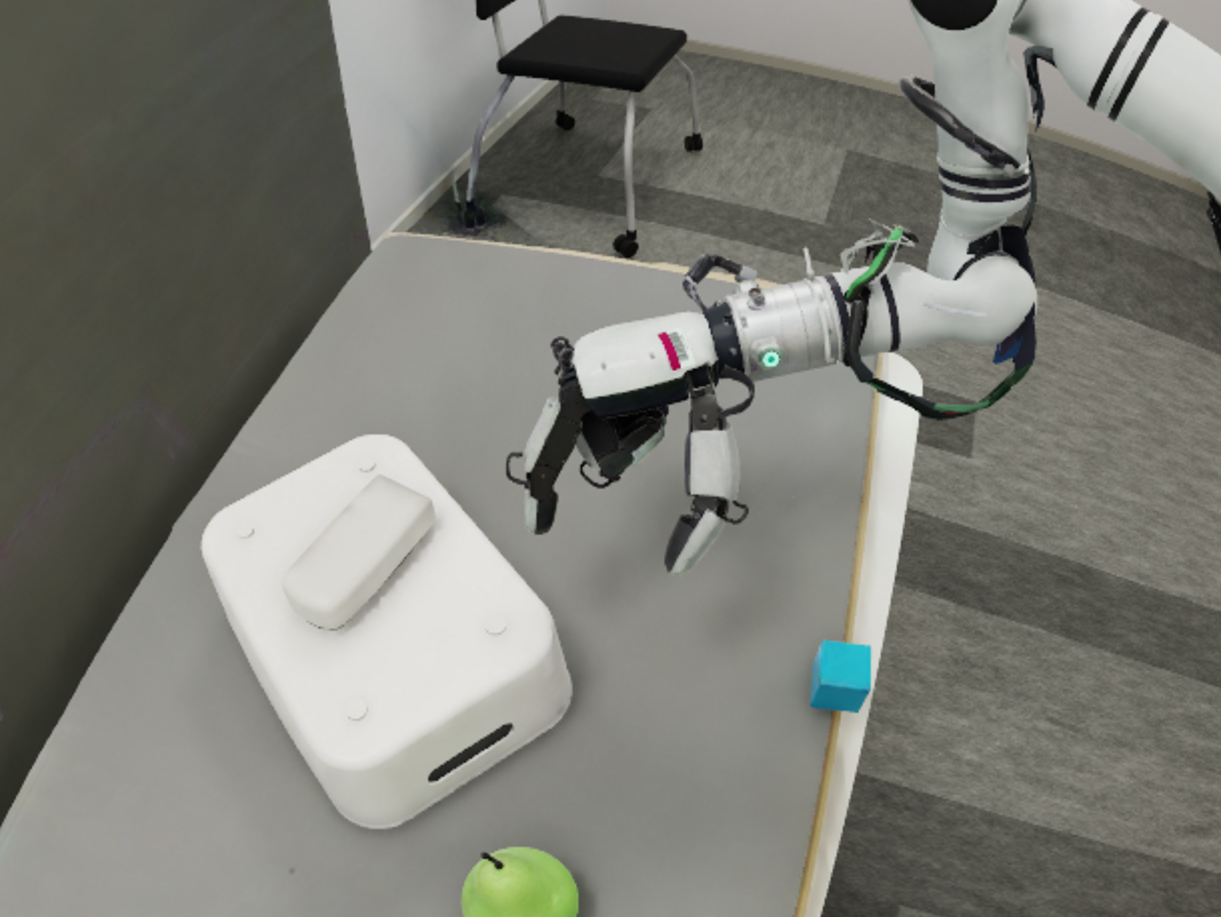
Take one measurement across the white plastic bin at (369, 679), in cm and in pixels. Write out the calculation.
True size ≈ 19.0 cm
Edge pixels: (268, 695), (496, 548)
Size in pixels = sqrt((496 - 268)^2 + (695 - 548)^2) = 271 px
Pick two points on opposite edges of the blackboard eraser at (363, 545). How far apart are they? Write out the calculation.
True size ≈ 11.9 cm
Edge pixels: (300, 615), (414, 490)
Size in pixels = sqrt((414 - 300)^2 + (615 - 490)^2) = 169 px
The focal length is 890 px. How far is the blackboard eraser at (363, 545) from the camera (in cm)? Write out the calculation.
Distance from the camera = focal length * true size / size in pixels = 890 * 11.9 / 169 = 62.7 cm
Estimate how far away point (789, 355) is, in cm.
53.0
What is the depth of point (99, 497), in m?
0.843
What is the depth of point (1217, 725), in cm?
147.1
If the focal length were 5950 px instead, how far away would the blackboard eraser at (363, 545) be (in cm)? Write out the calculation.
Distance from the camera = focal length * true size / size in pixels = 5950 * 11.9 / 169 = 419.0 cm
